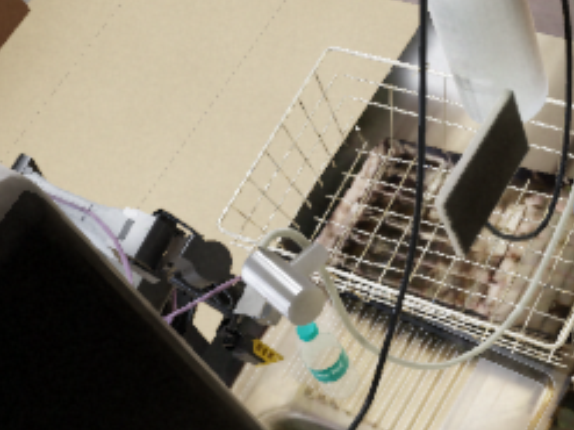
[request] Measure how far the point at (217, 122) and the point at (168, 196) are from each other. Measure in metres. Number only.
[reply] 0.28
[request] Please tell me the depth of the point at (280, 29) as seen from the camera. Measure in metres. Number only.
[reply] 3.36
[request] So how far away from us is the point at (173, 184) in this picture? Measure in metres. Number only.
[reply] 3.17
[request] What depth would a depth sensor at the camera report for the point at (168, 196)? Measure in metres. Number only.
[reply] 3.15
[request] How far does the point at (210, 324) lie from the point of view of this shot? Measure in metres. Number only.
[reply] 2.87
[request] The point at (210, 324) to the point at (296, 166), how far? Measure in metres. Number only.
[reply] 0.52
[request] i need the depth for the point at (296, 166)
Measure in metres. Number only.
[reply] 3.05
